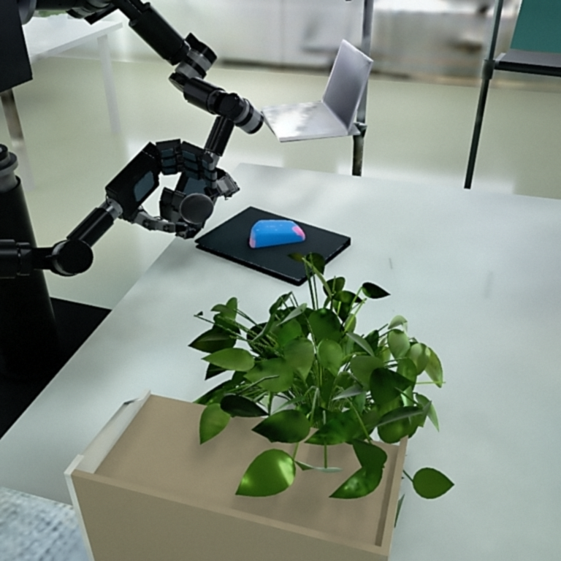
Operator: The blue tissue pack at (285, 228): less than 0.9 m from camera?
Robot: No.
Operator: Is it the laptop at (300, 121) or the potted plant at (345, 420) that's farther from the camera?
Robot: The laptop.
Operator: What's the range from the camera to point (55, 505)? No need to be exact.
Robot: 0.9 m.
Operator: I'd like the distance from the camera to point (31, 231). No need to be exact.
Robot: 1.5 m.
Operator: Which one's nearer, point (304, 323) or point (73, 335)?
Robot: Point (304, 323).
